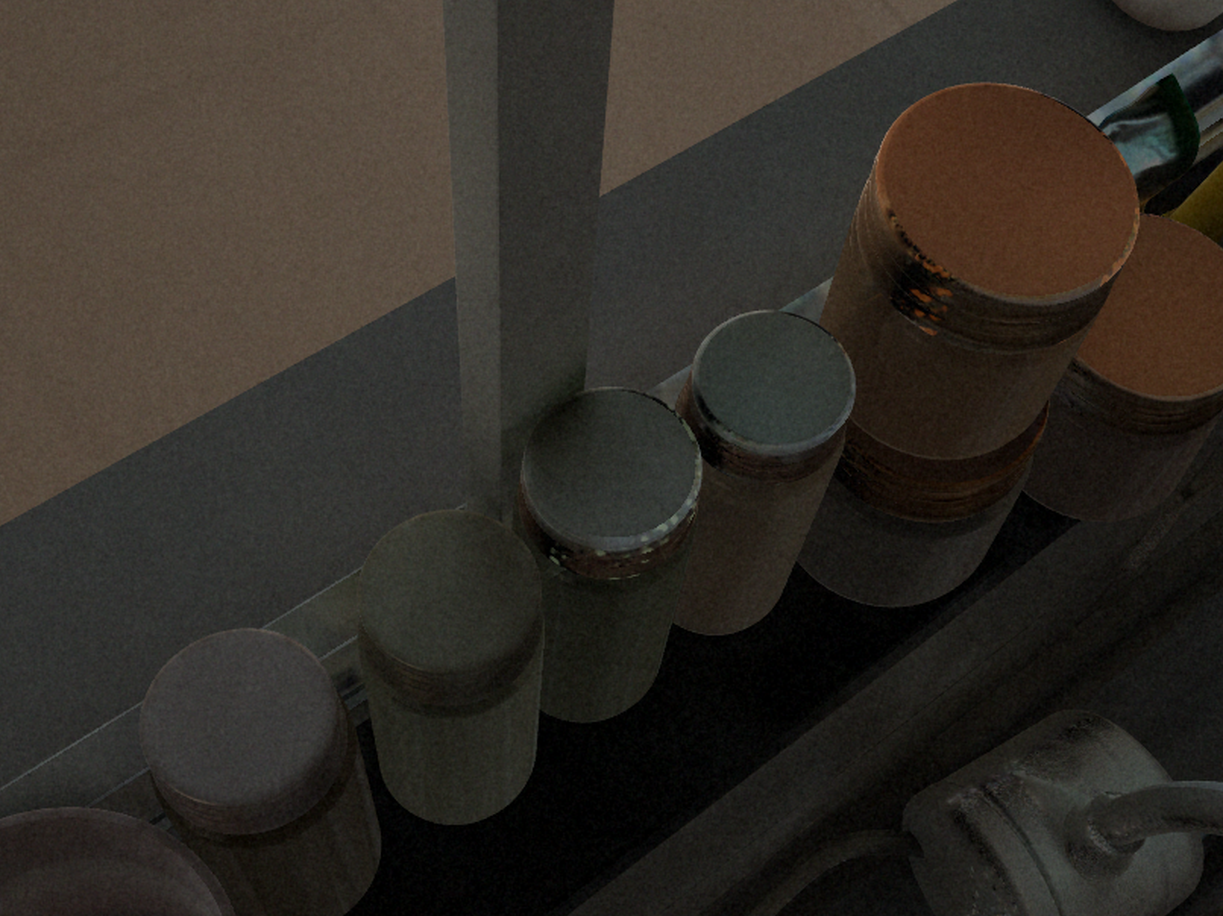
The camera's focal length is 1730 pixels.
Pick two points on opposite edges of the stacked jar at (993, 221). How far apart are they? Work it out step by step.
True size ~ 9.7 cm
Endpoints: (883, 443), (1055, 98)
Size in the image = sqrt((1055 - 883)**2 + (443 - 98)**2) = 385 px
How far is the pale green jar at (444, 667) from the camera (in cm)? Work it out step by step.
True size ~ 4.0 cm
Endpoints: (362, 670), (543, 664)
Size in the image = sqrt((543 - 362)**2 + (670 - 664)**2) = 181 px
Depth = focal length * true size / size in the image = 1730 * 4.0 / 181 = 38.2 cm
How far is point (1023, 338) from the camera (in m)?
0.399
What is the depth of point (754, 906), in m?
0.716
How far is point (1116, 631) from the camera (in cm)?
86.0
